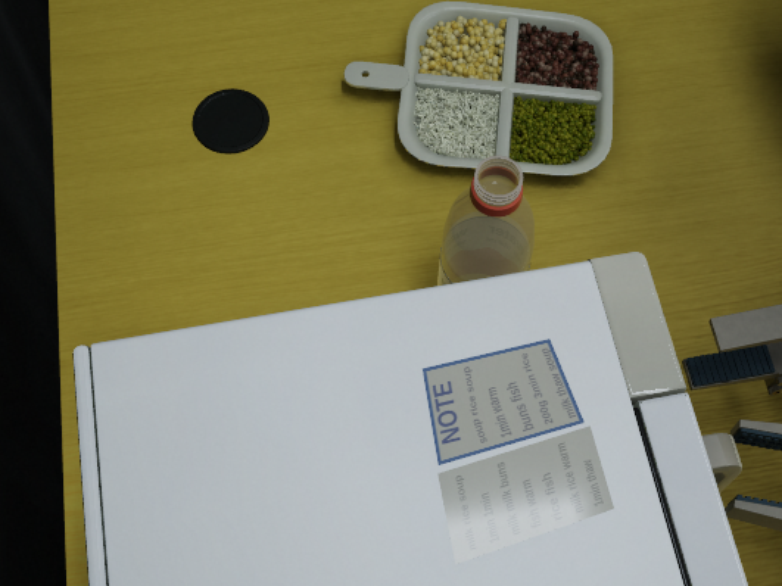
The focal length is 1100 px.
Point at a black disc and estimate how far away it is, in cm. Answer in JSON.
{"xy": [233, 109], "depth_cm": 88.4}
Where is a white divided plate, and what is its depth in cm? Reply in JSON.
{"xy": [603, 96], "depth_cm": 88.1}
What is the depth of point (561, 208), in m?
0.861
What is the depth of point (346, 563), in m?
0.493
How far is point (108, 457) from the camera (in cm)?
50.9
